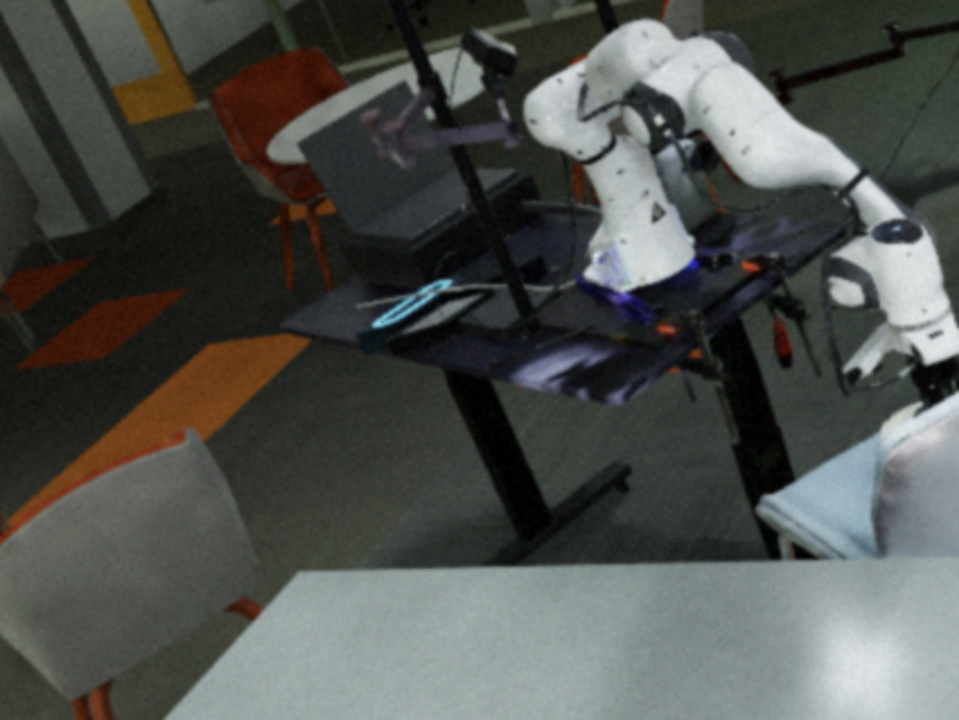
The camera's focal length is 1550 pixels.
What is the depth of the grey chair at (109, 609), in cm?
310.6
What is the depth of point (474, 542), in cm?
404.4
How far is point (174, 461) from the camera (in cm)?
308.2
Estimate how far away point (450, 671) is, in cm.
175.8
